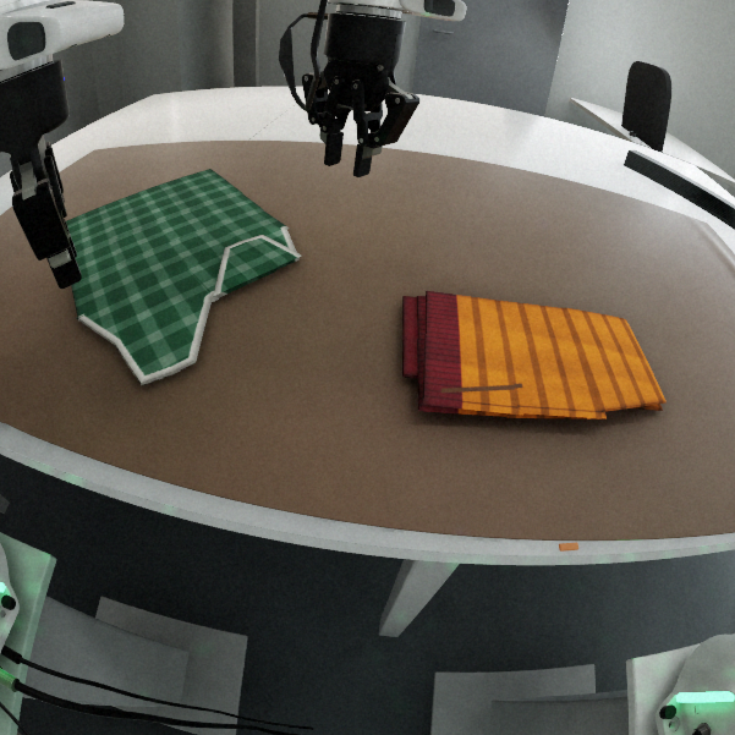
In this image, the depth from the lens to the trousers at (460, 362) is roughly 0.360 m.
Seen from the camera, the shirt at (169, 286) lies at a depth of 0.439 m.
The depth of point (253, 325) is 0.408 m.
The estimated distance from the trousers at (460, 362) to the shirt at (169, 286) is 0.328 m.
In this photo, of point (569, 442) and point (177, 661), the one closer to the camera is point (569, 442).
